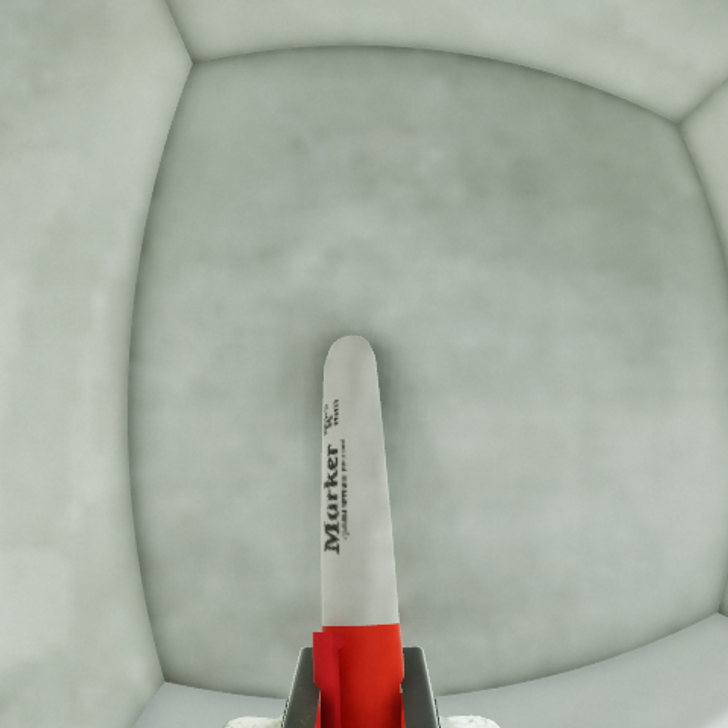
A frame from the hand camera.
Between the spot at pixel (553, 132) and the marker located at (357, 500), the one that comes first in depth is the marker located at (357, 500).
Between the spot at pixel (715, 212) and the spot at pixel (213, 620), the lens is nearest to the spot at pixel (213, 620).
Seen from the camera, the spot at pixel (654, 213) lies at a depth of 148 millimetres.
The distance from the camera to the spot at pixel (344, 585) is 74 millimetres.
